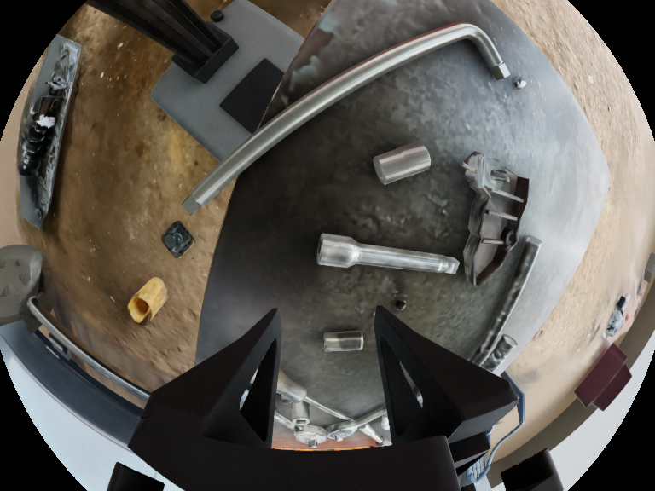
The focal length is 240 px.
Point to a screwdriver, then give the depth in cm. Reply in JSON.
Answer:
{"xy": [293, 394], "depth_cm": 23.6}

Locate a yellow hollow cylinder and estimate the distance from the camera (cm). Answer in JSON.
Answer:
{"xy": [159, 291], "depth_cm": 91.1}

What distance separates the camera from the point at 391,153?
15.5cm

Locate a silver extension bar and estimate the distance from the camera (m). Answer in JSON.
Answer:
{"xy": [350, 254], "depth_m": 0.173}

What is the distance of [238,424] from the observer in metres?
0.050

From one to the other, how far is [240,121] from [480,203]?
0.659 metres

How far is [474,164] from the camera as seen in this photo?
0.493 feet

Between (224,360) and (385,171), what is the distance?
144 millimetres

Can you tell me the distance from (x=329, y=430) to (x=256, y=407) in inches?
12.88

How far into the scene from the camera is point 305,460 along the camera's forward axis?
0.031 m

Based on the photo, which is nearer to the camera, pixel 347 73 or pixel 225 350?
pixel 225 350

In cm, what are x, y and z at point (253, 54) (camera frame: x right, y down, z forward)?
(-21.9, -56.9, 51.8)

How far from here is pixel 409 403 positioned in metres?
0.081

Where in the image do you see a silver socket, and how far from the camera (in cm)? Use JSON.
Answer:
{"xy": [405, 155], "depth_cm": 15.1}

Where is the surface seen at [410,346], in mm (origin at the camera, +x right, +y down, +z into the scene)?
(27, 33, 68)

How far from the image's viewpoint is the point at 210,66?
47.3cm

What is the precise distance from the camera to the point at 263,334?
0.268 feet

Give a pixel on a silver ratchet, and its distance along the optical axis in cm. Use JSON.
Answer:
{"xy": [305, 431], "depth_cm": 29.1}

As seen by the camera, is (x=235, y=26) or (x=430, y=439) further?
(x=235, y=26)

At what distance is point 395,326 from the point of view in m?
0.084

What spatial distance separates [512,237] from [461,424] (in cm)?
22.4

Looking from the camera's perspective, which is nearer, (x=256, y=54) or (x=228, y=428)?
(x=228, y=428)
